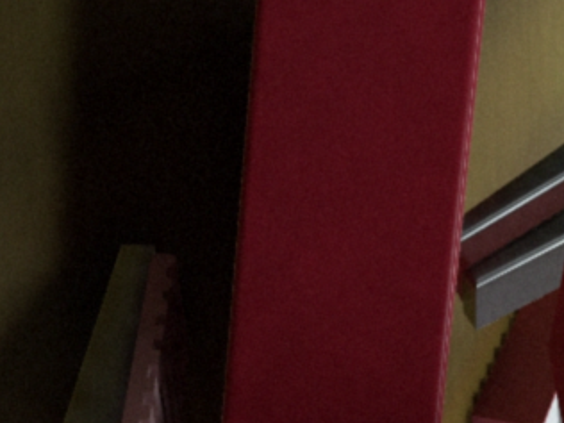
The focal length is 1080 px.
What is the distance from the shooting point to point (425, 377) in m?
0.117

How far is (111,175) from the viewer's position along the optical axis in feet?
0.491

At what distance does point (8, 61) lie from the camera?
0.425 ft

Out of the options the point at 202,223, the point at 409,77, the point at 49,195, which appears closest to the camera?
the point at 409,77

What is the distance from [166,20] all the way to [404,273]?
0.200 feet

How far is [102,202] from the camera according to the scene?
149 millimetres

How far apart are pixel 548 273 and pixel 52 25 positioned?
10.4 centimetres

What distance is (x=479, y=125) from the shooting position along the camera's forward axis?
28.8 centimetres

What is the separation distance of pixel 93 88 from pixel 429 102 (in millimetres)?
50

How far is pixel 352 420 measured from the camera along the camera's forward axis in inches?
4.65

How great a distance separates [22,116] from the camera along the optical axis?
133 mm

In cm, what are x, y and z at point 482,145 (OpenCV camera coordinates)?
(5.5, -1.8, 29.3)

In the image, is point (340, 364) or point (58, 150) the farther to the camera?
point (58, 150)

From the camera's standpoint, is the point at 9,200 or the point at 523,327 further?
the point at 523,327

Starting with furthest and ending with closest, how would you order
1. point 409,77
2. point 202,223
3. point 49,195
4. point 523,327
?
point 523,327, point 202,223, point 49,195, point 409,77

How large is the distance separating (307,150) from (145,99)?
45 mm

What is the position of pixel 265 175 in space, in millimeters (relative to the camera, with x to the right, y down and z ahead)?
(-2, -4, 117)

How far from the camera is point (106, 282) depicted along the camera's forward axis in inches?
5.96

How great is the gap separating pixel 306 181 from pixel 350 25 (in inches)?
0.68

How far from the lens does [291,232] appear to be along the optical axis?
0.117 m

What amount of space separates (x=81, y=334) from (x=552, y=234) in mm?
86

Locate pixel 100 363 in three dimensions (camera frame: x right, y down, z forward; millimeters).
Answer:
(-21, 18, 125)
